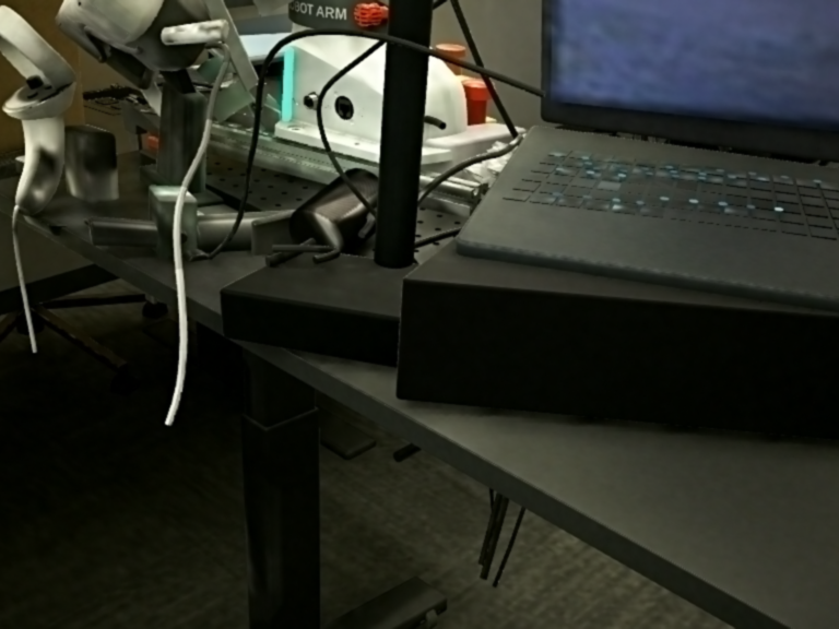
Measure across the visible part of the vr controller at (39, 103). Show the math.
Real size ≈ 15.6 cm
Edges: (25, 20), (55, 192)
Apparent size = √((55 - 25)² + (192 - 20)²) = 175 px
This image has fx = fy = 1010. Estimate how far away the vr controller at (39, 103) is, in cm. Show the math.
Depth = focal length · real size / apparent size = 1010 · 15.6 / 175 = 90.0 cm
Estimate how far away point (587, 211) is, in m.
0.71
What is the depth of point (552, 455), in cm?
62.6
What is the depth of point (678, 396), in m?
0.64
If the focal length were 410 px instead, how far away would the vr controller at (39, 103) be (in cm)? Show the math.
Depth = focal length · real size / apparent size = 410 · 15.6 / 175 = 36.5 cm
